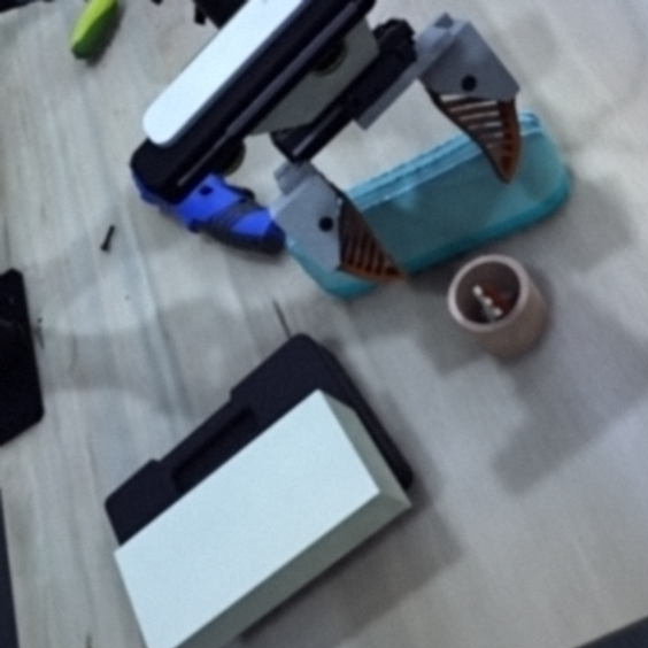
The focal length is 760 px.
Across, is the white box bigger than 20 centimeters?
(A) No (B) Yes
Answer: (A) No
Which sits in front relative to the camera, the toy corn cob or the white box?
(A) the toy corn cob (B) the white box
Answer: (B) the white box
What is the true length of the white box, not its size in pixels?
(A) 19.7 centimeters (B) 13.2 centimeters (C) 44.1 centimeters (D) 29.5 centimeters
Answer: (A) 19.7 centimeters
